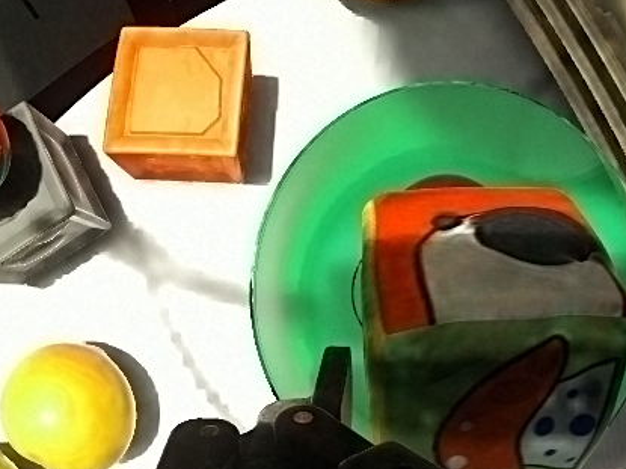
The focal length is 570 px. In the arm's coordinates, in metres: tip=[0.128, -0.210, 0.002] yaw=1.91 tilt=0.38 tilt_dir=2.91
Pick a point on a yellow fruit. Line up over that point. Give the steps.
Yellow fruit: at (76, 413)
Where the gripper would land: (423, 336)
Error right in the image: about -0.144 m
Error up in the image: about -0.030 m
Image right, in the arm's axes = (cos(yaw), sin(yaw)) = (cos(1.91), sin(1.91)) = (-0.333, 0.943)
Image up, in the arm's axes = (-sin(yaw), cos(yaw)) = (-0.943, -0.333)
Move = error right * image right + error up * image up = -0.144 * (-0.333, 0.943) + (-0.030) * (-0.943, -0.333) = (0.076, -0.126) m
Target = tip + move = (0.128, -0.210) + (0.076, -0.126) = (0.204, -0.336) m
Distance to move = sqrt(0.076^2 + (-0.126)^2) = 0.147 m
Already lined up (within 0.02 m)? 0.147 >= 0.02, so no
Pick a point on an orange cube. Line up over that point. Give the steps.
Orange cube: at (186, 131)
Where the gripper would land: (423, 336)
Error right in the image: about -0.101 m
Error up in the image: about 0.080 m
Image right, in the arm's axes = (cos(yaw), sin(yaw)) = (cos(1.91), sin(1.91)) = (-0.333, 0.943)
Image up, in the arm's axes = (-sin(yaw), cos(yaw)) = (-0.943, -0.333)
Move = error right * image right + error up * image up = -0.101 * (-0.333, 0.943) + 0.080 * (-0.943, -0.333) = (-0.042, -0.122) m
Target = tip + move = (0.128, -0.210) + (-0.042, -0.122) = (0.086, -0.332) m
Distance to move = sqrt((-0.042)^2 + (-0.122)^2) = 0.129 m
Already lined up (within 0.02 m)? 0.129 >= 0.02, so no
